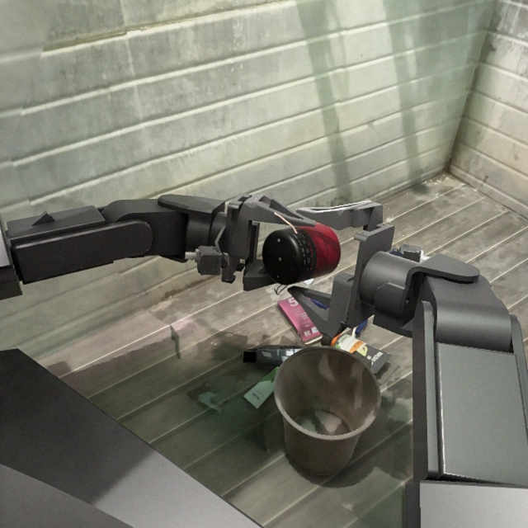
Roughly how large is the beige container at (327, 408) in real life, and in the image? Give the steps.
Physical size: about 17.5 cm
Opposite edges: (316, 345), (344, 466)
Size in pixels = sqrt((344 - 316)^2 + (466 - 345)^2) = 124 px
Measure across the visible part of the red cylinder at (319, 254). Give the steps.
Physical size: about 6.2 cm
Opposite edges: (315, 224), (323, 275)
Size in pixels = sqrt((323 - 315)^2 + (275 - 224)^2) = 52 px
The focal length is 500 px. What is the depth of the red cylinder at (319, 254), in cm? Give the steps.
Depth = focal length * physical size / size in pixels = 500 * 6.2 / 52 = 59.6 cm
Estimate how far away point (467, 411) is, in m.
0.35
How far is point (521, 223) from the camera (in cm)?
113.7
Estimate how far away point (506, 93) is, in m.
1.07
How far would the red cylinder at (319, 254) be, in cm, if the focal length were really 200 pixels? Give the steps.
Depth = focal length * physical size / size in pixels = 200 * 6.2 / 52 = 23.8 cm
